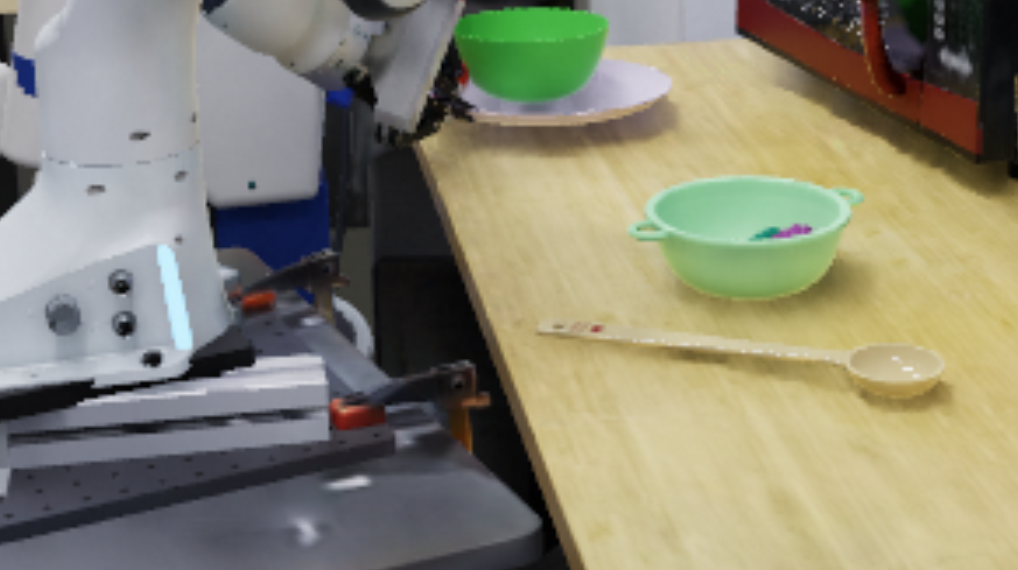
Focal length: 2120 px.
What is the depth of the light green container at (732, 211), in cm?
159.3
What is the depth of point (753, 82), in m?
2.181
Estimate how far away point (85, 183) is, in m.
1.434
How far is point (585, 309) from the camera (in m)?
1.591
